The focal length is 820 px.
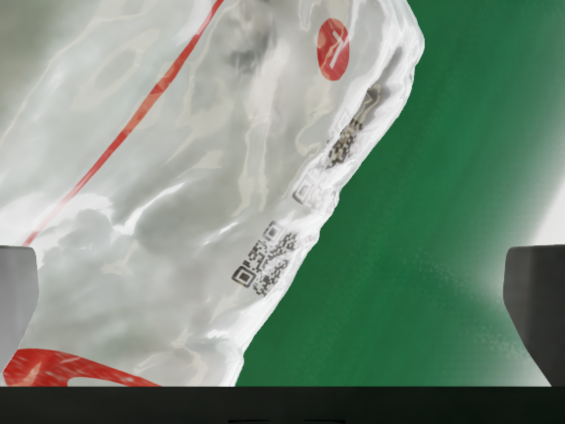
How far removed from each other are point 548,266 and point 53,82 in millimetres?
141

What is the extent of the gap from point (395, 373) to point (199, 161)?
0.272 m

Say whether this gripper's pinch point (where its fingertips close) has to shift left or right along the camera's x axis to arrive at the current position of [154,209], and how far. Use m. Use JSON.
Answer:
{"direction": "left", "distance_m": 0.040}

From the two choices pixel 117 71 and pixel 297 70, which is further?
pixel 297 70

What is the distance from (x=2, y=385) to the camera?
0.258 meters

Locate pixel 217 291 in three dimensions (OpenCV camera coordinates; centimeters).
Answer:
(-2.4, 2.9, 29.8)

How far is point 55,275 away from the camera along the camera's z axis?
0.257m

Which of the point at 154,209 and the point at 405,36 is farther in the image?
the point at 405,36

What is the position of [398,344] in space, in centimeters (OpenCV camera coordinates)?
(6.8, 7.8, 48.4)

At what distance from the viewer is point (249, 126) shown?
270 mm

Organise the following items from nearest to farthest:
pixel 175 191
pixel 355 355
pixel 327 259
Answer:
1. pixel 175 191
2. pixel 327 259
3. pixel 355 355

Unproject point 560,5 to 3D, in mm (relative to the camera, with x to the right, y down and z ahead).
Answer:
(153, -113, 455)

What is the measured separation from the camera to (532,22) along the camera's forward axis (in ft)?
1.462

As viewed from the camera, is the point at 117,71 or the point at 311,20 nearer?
the point at 117,71

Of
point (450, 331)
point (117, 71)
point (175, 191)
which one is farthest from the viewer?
point (450, 331)

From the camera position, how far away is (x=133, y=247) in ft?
0.898

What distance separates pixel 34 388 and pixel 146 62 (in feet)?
0.634

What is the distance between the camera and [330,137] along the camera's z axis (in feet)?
0.961

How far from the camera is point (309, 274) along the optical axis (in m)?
0.415

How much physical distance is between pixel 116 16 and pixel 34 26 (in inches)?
0.90

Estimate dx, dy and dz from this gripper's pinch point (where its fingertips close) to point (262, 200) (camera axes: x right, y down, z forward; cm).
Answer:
(-0.5, -1.4, 13.8)

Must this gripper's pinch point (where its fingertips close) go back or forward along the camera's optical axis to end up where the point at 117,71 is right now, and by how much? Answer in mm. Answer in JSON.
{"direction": "forward", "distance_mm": 79}

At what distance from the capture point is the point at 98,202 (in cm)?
25.0

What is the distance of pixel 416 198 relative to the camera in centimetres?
44.4

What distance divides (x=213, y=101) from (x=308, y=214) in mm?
68

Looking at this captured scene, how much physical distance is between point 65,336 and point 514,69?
294mm

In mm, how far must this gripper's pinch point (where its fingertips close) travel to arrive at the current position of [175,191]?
122
